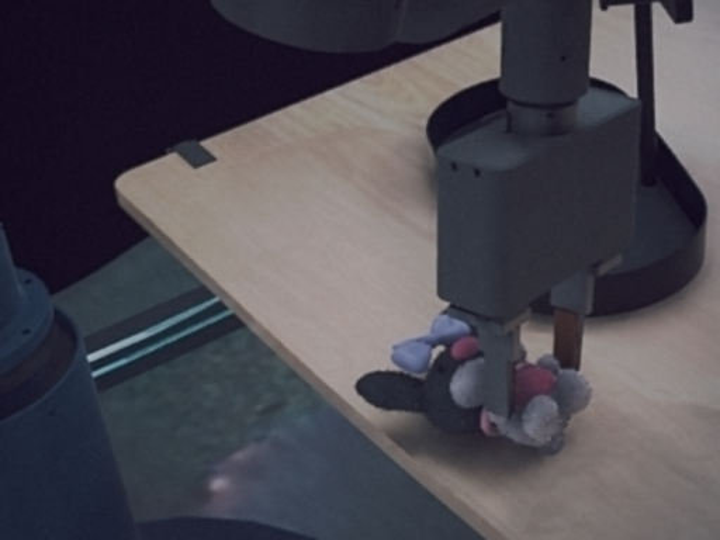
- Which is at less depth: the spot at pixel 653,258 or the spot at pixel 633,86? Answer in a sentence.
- Depth-wise, of the spot at pixel 653,258 and the spot at pixel 633,86, the nearer is the spot at pixel 653,258.
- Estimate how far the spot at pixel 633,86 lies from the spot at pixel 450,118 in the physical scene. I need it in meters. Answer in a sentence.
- A straight line from the spot at pixel 450,118 to the spot at pixel 633,86 would be 0.16 meters long.
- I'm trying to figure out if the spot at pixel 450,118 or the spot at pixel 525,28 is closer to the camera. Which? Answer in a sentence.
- Looking at the spot at pixel 450,118 and the spot at pixel 525,28, what sits nearer the lens is the spot at pixel 525,28.
